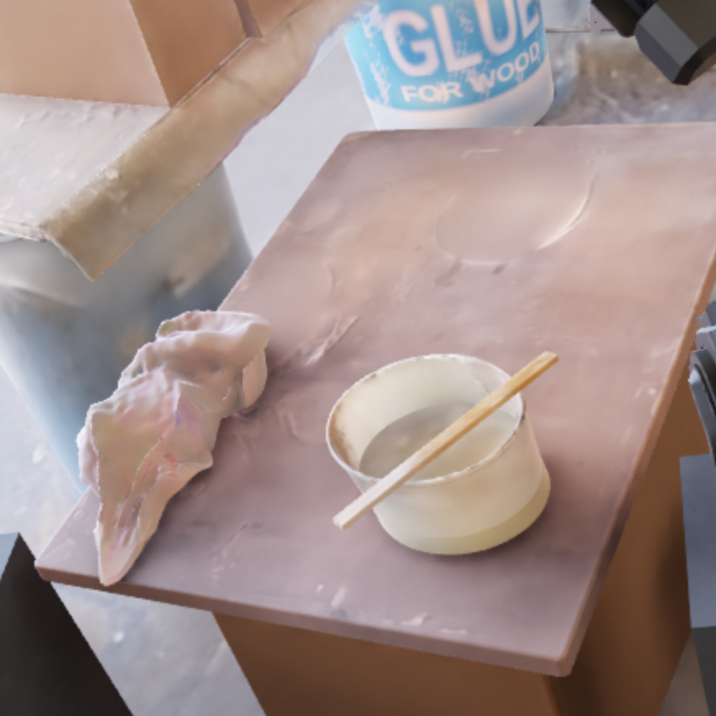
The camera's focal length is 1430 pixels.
The camera sees the crumpled cloth located at (143,472) at a depth of 1016 mm.
The spot at (189,369) lies at roughly 1058 mm from the camera.
The spot at (703,40) lies at roughly 725 mm from the camera.
The camera sees the spot at (174,326) at a depth of 1125 mm.
The camera sees the spot at (246,81) at a depth of 1387 mm.
The camera's distance to the spot at (58,213) is greater than its distance to the spot at (163,479) by 216 mm.
